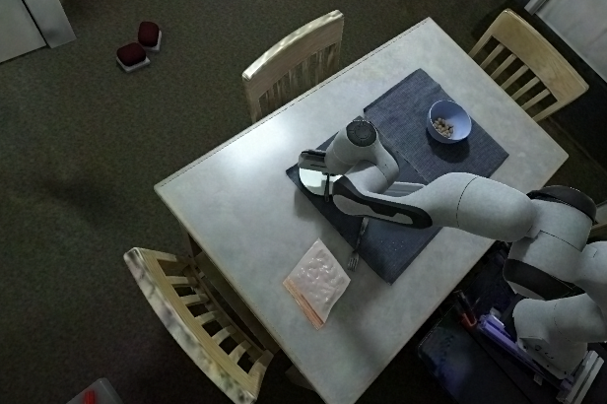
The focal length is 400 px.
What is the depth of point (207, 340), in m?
0.886
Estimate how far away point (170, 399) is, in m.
1.528
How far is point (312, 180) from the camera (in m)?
1.183
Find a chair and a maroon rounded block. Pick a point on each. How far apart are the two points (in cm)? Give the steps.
Chair: pixel (164, 289), depth ≈ 87.8 cm
Maroon rounded block: pixel (134, 60), depth ≈ 195.9 cm
Difference across the image ≈ 101.6 cm
Depth difference = 195.9 − 87.8 = 108.1 cm
Total distance = √(difference across the image² + depth difference²) = √(101.6² + 108.1²) = 148.4 cm
